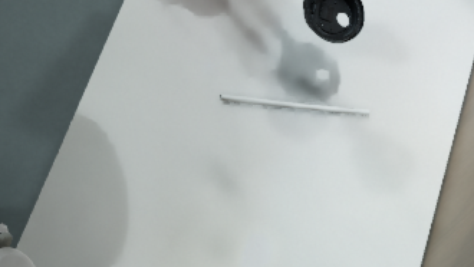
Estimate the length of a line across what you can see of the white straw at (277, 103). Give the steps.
True size ≈ 21.4 cm
Opposite edges: (219, 97), (368, 113)
Apparent size = √((368 − 219)² + (113 − 97)²) = 150 px
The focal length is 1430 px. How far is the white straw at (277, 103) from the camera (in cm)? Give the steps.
Distance = focal length × true size ÷ apparent size = 1430 × 21.4 ÷ 150 = 204.0 cm
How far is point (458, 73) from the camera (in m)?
2.09
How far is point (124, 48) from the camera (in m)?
1.90
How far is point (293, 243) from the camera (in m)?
1.86
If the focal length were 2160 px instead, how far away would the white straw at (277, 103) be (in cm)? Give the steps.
Distance = focal length × true size ÷ apparent size = 2160 × 21.4 ÷ 150 = 308.2 cm
